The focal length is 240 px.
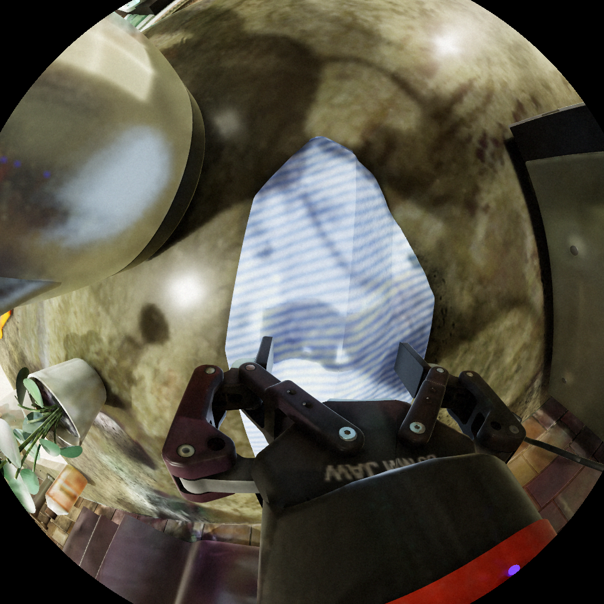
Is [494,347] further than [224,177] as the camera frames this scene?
Yes

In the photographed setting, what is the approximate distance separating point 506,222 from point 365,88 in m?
0.161

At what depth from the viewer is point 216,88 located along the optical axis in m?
0.114

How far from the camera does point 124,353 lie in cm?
16.9

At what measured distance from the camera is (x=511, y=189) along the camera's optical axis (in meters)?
0.139

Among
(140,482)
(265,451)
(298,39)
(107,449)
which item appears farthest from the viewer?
(140,482)

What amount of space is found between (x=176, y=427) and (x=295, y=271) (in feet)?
0.338

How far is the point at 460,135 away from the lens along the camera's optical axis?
0.417 ft

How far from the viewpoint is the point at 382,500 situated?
0.099 ft

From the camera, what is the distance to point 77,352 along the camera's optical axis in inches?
6.61

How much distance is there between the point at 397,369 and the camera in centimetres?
15.3

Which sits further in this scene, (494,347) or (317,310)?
(494,347)

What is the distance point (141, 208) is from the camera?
8.1 centimetres

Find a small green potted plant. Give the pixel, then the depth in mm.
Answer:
(74, 412), 121 mm

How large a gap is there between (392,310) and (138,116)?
0.554 feet

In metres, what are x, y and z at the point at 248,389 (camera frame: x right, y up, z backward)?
(-0.025, -0.041, -0.105)

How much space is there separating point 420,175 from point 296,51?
0.443ft

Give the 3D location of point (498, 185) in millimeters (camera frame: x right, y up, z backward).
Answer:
(169, 100, -138)
